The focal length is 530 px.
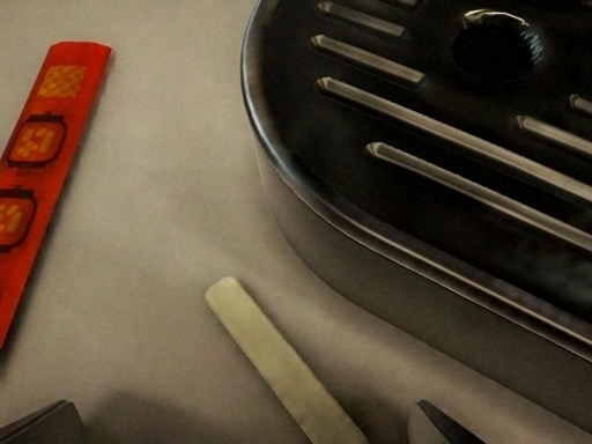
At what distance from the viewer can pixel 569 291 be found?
0.303ft

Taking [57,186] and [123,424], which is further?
[57,186]

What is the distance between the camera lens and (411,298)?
0.365 ft

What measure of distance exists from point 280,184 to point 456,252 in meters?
0.041

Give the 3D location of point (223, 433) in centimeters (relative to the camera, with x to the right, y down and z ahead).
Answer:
(-1.6, 4.8, 12.0)

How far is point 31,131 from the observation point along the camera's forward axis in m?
0.159

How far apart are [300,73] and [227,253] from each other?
2.04 inches

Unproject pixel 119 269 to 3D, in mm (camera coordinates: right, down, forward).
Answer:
(-47, 13, 141)

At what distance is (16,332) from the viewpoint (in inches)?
5.23

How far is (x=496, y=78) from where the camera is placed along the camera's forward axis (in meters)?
0.124

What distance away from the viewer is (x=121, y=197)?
0.500 ft

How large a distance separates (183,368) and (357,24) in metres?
0.094

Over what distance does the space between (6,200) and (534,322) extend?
136 mm

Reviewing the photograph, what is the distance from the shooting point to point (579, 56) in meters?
0.119

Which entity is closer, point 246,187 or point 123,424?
point 123,424

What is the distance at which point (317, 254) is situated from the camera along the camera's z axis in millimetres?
125

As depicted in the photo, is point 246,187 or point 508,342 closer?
point 508,342
